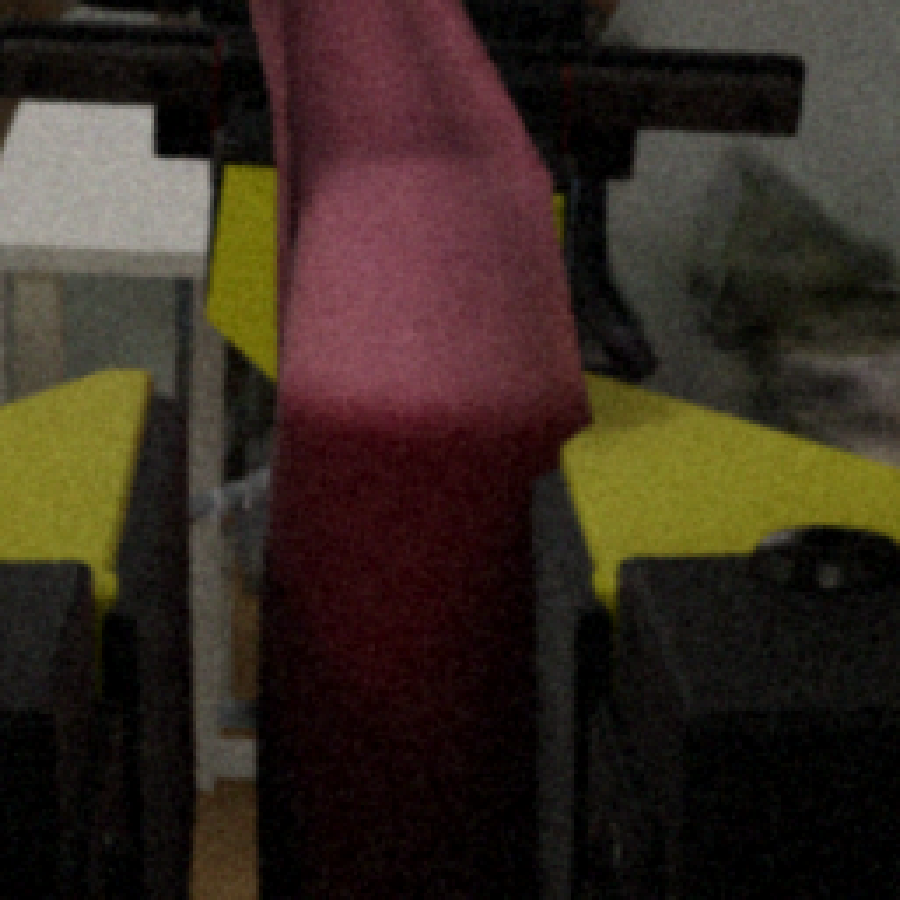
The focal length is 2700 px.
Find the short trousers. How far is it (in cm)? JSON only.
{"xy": [393, 506], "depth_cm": 9.5}
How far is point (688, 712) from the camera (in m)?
0.066
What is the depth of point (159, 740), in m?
0.088
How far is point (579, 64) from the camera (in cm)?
45.2
